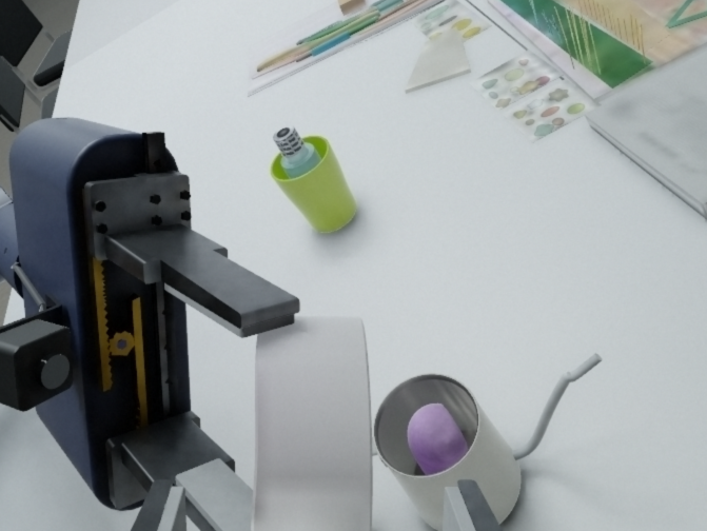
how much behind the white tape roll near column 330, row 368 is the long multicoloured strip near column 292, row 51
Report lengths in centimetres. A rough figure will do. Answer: 89cm, approximately.
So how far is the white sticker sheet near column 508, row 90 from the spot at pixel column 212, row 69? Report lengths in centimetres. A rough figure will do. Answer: roughly 64cm
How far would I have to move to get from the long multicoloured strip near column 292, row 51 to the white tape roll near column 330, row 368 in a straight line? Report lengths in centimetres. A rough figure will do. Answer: I get 97cm.
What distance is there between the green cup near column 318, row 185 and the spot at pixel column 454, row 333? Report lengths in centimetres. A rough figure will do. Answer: Roughly 21cm.
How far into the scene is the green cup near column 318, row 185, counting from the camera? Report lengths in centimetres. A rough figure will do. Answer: That's 67cm.
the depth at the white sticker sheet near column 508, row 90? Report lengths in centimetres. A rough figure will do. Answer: The depth is 75cm.
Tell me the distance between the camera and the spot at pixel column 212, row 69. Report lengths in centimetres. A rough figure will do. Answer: It's about 117cm away.
